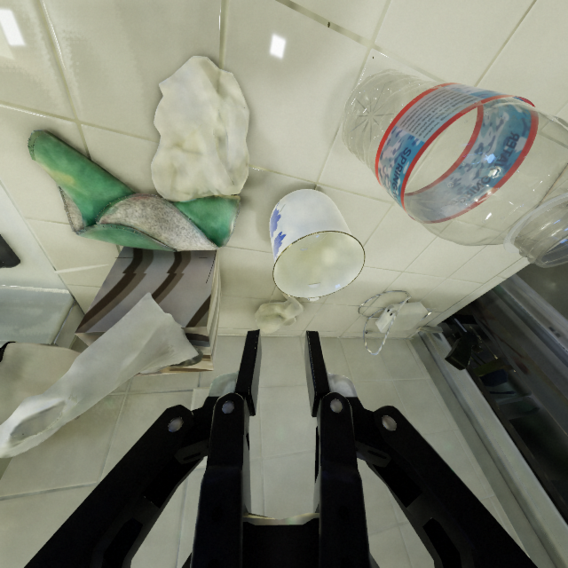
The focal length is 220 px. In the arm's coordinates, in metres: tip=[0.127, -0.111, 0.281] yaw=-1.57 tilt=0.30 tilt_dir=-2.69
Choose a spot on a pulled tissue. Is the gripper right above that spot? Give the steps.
Pulled tissue: at (144, 328)
Spot straight below the gripper: (262, 191)
Error right in the picture: about -0.102 m
Error up in the picture: about -0.030 m
Picture right, in the arm's axes = (cos(yaw), sin(yaw)) = (cos(-1.57), sin(-1.57)) = (0.001, -1.000)
Picture up, in the arm's axes = (-sin(yaw), cos(yaw)) = (1.000, 0.001)
Move = error right * picture right + error up * picture up = -0.102 * (0.001, -1.000) + (-0.030) * (1.000, 0.001) = (-0.030, 0.102) m
New position = tip + move = (0.127, -0.111) + (-0.030, 0.102) = (0.097, -0.009) m
Length of the move = sqrt((-0.030)^2 + 0.102^2) = 0.106 m
Lined up (within 0.02 m)? 0.106 >= 0.02, so no
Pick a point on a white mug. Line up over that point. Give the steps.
White mug: at (309, 229)
Spot straight below the gripper: (262, 191)
Error right in the picture: about 0.035 m
Error up in the picture: about 0.009 m (measured parallel to the ground, though from here the point appears below the landing spot)
Picture right, in the arm's axes = (cos(yaw), sin(yaw)) = (cos(-1.57), sin(-1.57)) = (0.001, -1.000)
Picture up, in the arm's axes = (-sin(yaw), cos(yaw)) = (1.000, 0.001)
Move = error right * picture right + error up * picture up = 0.035 * (0.001, -1.000) + 0.009 * (1.000, 0.001) = (0.009, -0.035) m
New position = tip + move = (0.127, -0.111) + (0.009, -0.035) = (0.136, -0.146) m
Length of the move = sqrt(0.009^2 + (-0.035)^2) = 0.036 m
Already lined up (within 0.02 m)? 0.036 >= 0.02, so no
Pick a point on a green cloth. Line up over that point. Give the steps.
Green cloth: at (91, 215)
Spot straight below the gripper: (262, 191)
Error right in the picture: about -0.178 m
Error up in the picture: about -0.006 m
Picture right, in the arm's axes = (cos(yaw), sin(yaw)) = (cos(-1.57), sin(-1.57)) = (0.001, -1.000)
Picture up, in the arm's axes = (-sin(yaw), cos(yaw)) = (1.000, 0.001)
Move = error right * picture right + error up * picture up = -0.178 * (0.001, -1.000) + (-0.006) * (1.000, 0.001) = (-0.006, 0.178) m
New position = tip + move = (0.127, -0.111) + (-0.006, 0.178) = (0.121, 0.067) m
Length of the move = sqrt((-0.006)^2 + 0.178^2) = 0.178 m
Already lined up (within 0.02 m)? 0.178 >= 0.02, so no
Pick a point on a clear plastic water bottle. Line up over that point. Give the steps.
Clear plastic water bottle: at (451, 149)
Spot straight below the gripper: (262, 191)
Error right in the picture: about 0.079 m
Error up in the picture: about 0.086 m
Picture right, in the arm's axes = (cos(yaw), sin(yaw)) = (cos(-1.57), sin(-1.57)) = (0.001, -1.000)
Picture up, in the arm's axes = (-sin(yaw), cos(yaw)) = (1.000, 0.001)
Move = error right * picture right + error up * picture up = 0.079 * (0.001, -1.000) + 0.086 * (1.000, 0.001) = (0.086, -0.079) m
New position = tip + move = (0.127, -0.111) + (0.086, -0.079) = (0.213, -0.190) m
Length of the move = sqrt(0.086^2 + (-0.079)^2) = 0.117 m
Already lined up (within 0.02 m)? 0.117 >= 0.02, so no
